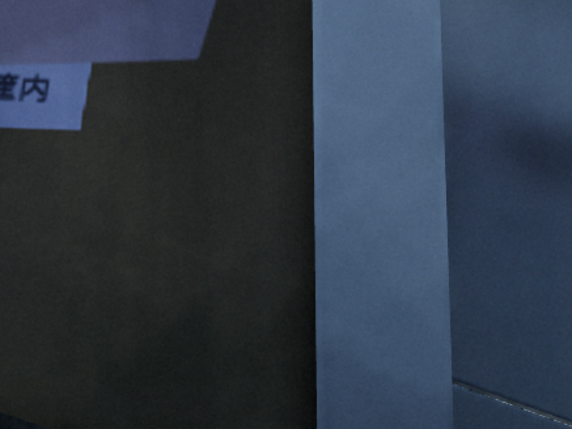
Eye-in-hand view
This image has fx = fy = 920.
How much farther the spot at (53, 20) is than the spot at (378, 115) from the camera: 1.0 in.
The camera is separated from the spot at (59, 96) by 4.6 in.
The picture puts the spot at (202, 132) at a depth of 4.6 in.
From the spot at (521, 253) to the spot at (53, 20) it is 4.3 in.
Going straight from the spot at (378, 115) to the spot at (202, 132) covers 1.2 in.
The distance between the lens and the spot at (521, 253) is 7.4 in.
